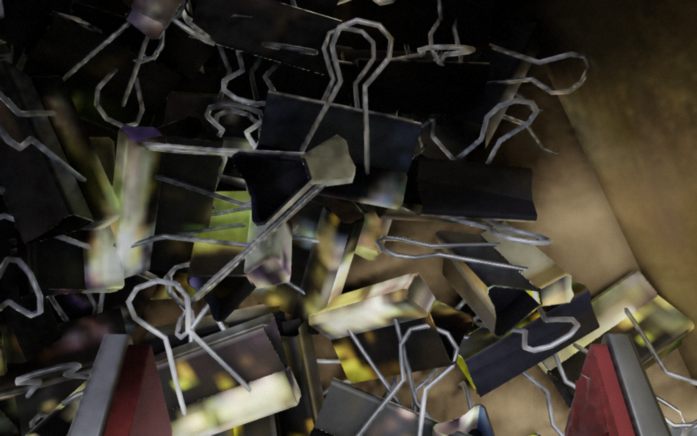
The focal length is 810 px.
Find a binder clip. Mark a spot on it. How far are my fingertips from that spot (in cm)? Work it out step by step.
Where the fingertips would meet: pixel (366, 388), depth ≈ 11.8 cm
Binder clip: pixel (376, 148), depth ≈ 21.6 cm
Ahead = object depth − fingertip depth = 21.6 − 11.8 = 9.8 cm
Right of the fingertips ≈ 0.5 cm
Down from the fingertips ≈ -4.3 cm
Total distance = √(ahead² + right² + down²) = √(9.8² + 0.5² + (-4.3)²) = 10.7 cm
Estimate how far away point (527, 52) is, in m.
0.254
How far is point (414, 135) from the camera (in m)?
0.214
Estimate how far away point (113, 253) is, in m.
0.214
